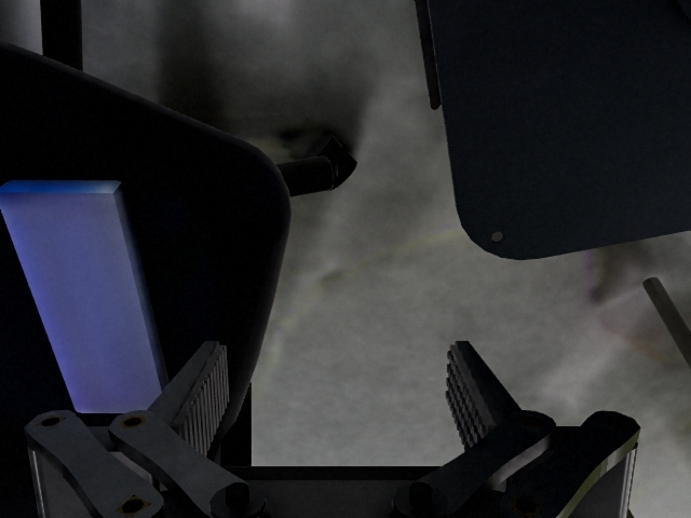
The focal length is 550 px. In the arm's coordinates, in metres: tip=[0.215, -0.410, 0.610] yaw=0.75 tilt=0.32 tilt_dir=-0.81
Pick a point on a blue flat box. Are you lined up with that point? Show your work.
Blue flat box: at (117, 339)
Going straight down, the gripper lands at: (341, 43)
Gap right in the image ≈ -0.122 m
Gap up in the image ≈ -0.056 m
Image right, in the arm's axes = (cos(yaw), sin(yaw)) = (cos(0.75), sin(0.75)) = (0.732, 0.682)
Image up, in the arm's axes = (-sin(yaw), cos(yaw)) = (-0.682, 0.732)
Move = gap right · image right + gap up · image up = -0.122 · (0.732, 0.682) + (-0.056) · (-0.682, 0.732) = (-0.051, -0.124) m
Goal = tip + move = (0.215, -0.410) + (-0.051, -0.124) = (0.164, -0.534) m
Length of the move = √((-0.051)² + (-0.124)²) = 0.134 m
Lined up (within 0.02 m)? 0.134 ≥ 0.02, so no
